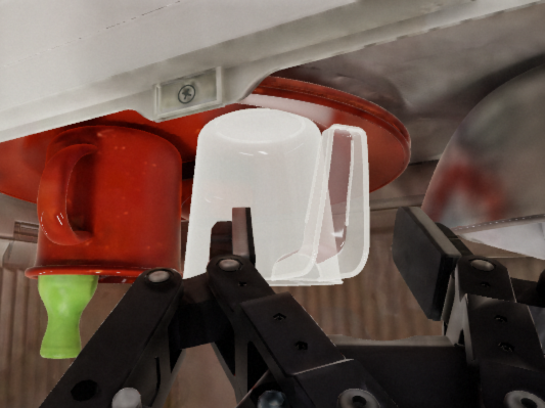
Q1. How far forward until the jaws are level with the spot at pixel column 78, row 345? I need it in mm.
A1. 47 millimeters

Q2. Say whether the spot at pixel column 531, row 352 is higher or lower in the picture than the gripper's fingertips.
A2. lower

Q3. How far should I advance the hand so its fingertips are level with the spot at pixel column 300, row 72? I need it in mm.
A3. 62 millimeters

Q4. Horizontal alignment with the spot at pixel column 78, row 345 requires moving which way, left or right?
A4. left

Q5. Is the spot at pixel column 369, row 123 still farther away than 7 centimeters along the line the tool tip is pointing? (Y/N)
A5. N

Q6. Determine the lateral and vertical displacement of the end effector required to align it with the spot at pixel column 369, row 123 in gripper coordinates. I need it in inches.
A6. right by 1.1 inches; up by 1.2 inches

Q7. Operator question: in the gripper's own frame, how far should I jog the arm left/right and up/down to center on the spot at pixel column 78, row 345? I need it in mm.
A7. left by 113 millimeters; down by 94 millimeters

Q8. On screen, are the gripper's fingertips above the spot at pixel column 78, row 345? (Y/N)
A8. Y

